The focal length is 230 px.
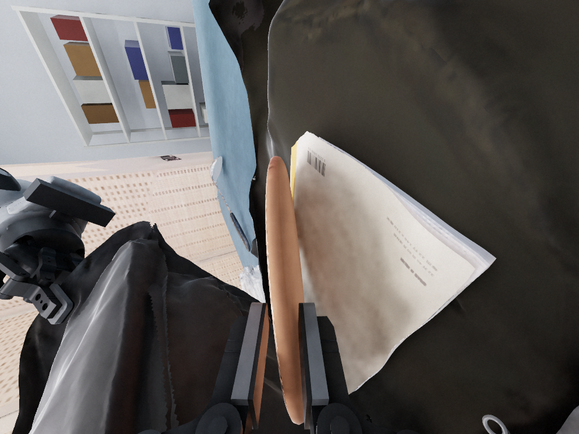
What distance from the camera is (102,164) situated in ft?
2.162

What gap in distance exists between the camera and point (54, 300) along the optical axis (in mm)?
216

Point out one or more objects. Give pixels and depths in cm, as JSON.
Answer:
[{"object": "ladle", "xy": [214, 173], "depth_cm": 61.6}]

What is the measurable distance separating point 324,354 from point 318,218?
0.361 ft

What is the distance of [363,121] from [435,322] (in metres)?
0.111

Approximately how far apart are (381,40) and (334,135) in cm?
5.2

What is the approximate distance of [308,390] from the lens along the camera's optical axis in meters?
0.069

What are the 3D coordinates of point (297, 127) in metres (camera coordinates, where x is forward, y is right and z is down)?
(0.162, 0.005, -0.064)

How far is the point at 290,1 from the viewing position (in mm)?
126

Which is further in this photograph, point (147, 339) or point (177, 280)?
point (177, 280)

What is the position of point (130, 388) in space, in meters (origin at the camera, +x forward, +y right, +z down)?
(0.132, -0.092, 0.100)

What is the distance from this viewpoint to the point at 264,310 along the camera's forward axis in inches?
3.71

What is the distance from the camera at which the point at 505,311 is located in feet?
0.278

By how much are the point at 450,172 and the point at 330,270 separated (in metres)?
0.125

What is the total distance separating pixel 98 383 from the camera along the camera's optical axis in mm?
128

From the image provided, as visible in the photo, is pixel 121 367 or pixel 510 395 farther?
pixel 121 367

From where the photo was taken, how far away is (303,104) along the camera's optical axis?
14.4 centimetres

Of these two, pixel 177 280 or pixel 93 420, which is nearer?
pixel 93 420
